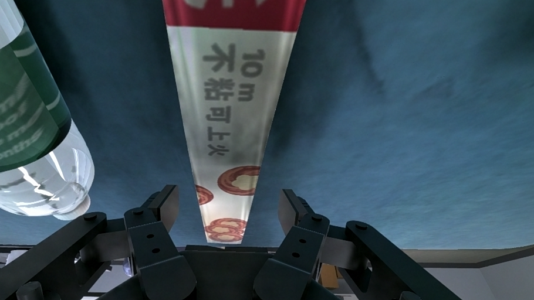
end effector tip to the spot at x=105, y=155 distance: 12.3 cm
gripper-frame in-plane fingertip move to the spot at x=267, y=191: 4.0 cm to the right, then 2.9 cm down
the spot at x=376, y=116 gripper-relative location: 10.0 cm to the right, then 5.5 cm up, then 1.3 cm forward
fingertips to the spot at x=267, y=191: 9.9 cm
